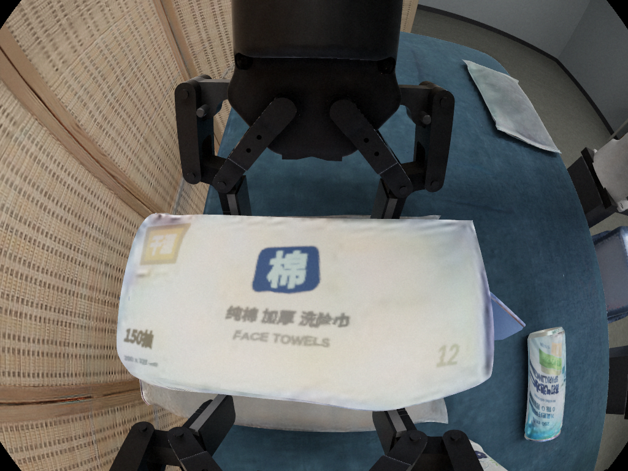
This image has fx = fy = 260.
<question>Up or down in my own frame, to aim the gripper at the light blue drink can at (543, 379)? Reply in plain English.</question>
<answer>For pointing at the light blue drink can at (543, 379), the required vertical shift in the gripper's own frame is down.</answer>
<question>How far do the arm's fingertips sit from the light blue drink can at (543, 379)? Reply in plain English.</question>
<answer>Right now, the light blue drink can at (543, 379) is 29.3cm from the gripper tips.</answer>
